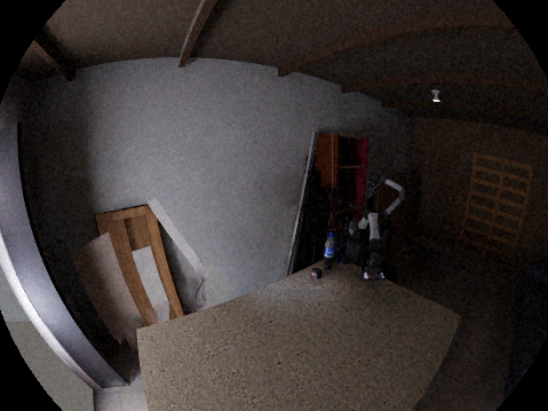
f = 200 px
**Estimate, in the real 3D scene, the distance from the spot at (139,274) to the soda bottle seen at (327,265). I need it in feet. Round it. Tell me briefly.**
Estimated: 5 ft.

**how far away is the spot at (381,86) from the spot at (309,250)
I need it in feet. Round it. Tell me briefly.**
Best guess: 6 ft.

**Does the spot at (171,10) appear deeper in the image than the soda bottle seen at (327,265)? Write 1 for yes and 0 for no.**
0

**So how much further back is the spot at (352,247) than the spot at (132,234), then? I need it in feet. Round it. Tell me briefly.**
Just about 1 ft.

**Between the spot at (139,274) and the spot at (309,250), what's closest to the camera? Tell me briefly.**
That would be the spot at (139,274).

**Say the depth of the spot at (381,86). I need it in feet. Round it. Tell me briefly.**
It's roughly 5 ft from the lens.

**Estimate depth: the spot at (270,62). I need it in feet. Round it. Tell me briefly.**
About 5 ft from the camera.

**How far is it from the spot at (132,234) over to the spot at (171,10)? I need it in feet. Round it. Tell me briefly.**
Roughly 5 ft in a straight line.

